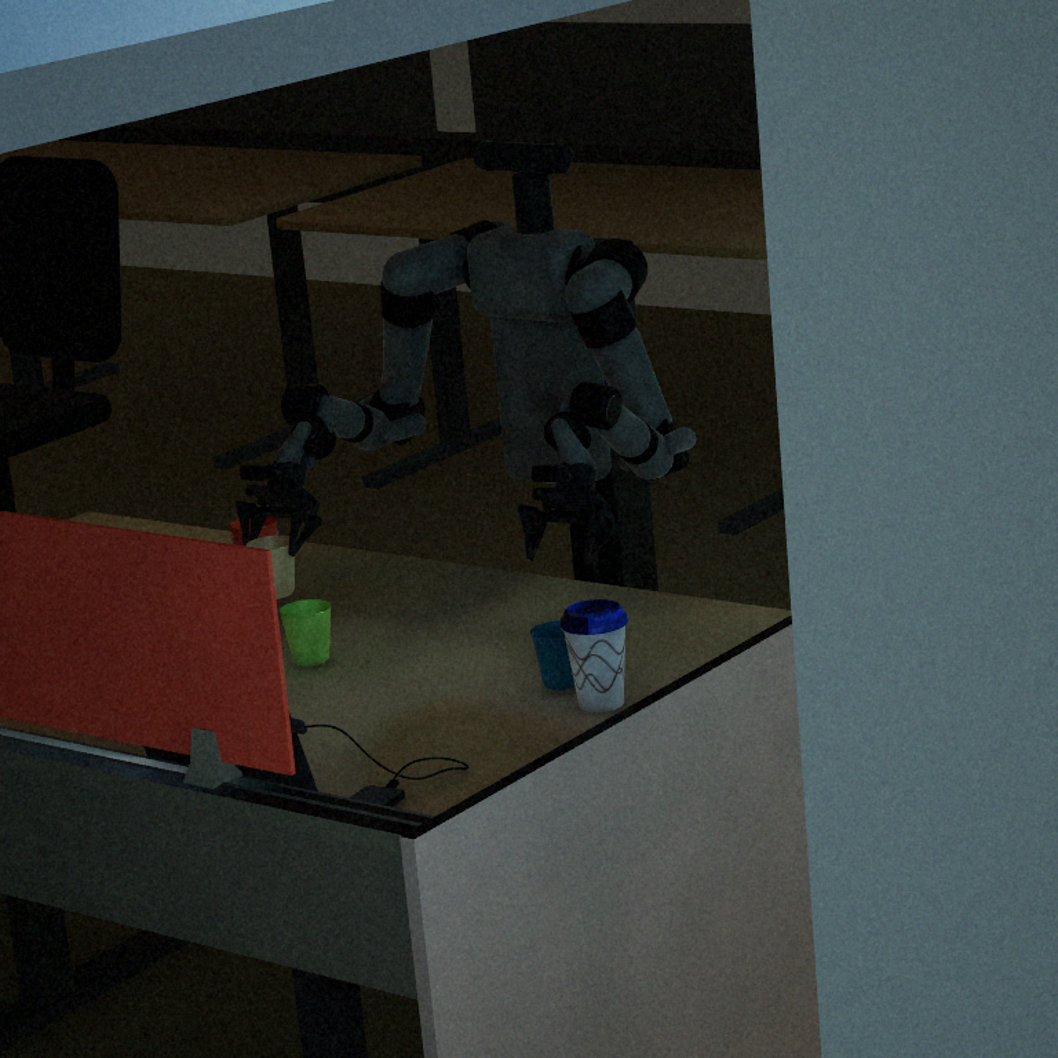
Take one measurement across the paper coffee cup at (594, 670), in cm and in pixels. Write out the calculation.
Actual size ≈ 7.3 cm
Opposite edges: (572, 672), (623, 668)
Size in pixels = √((623 − 572)² + (672 − 668)²) = 51 px
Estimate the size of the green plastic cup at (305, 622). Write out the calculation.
Actual size ≈ 10.7 cm
Opposite edges: (305, 599), (305, 666)
Size in pixels = 666 − 599 = 67 px
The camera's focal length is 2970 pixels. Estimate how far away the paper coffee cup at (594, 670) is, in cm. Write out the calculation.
Distance = focal length × actual size ÷ size in pixels = 2970 × 7.3 ÷ 51 = 425.1 cm
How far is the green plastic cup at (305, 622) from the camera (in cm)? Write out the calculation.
Distance = focal length × actual size ÷ size in pixels = 2970 × 10.7 ÷ 67 = 474.3 cm
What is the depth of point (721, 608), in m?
4.542
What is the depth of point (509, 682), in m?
4.312
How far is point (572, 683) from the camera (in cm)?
425.3
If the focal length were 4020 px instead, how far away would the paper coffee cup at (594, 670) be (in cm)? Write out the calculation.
Distance = focal length × actual size ÷ size in pixels = 4020 × 7.3 ÷ 51 = 575.4 cm
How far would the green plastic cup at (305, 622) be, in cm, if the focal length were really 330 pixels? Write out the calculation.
Distance = focal length × actual size ÷ size in pixels = 330 × 10.7 ÷ 67 = 52.7 cm
